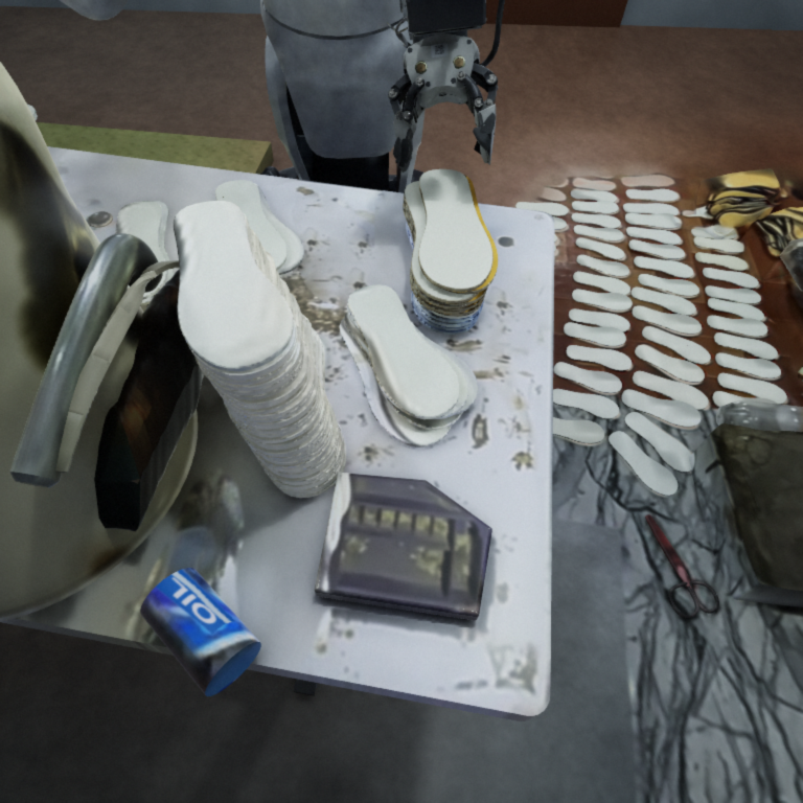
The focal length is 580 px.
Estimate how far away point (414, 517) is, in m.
0.472
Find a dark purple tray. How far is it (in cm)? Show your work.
Position in the image: (412, 520)
Edge pixels: (326, 531), (488, 556)
Size in pixels = √((488 − 326)² + (556 − 531)²) = 164 px
True size ≈ 12.9 cm
Distance from the camera = focal length × true size / size in pixels = 580 × 12.9 / 164 = 45.6 cm
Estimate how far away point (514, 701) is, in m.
0.413
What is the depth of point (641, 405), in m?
1.556
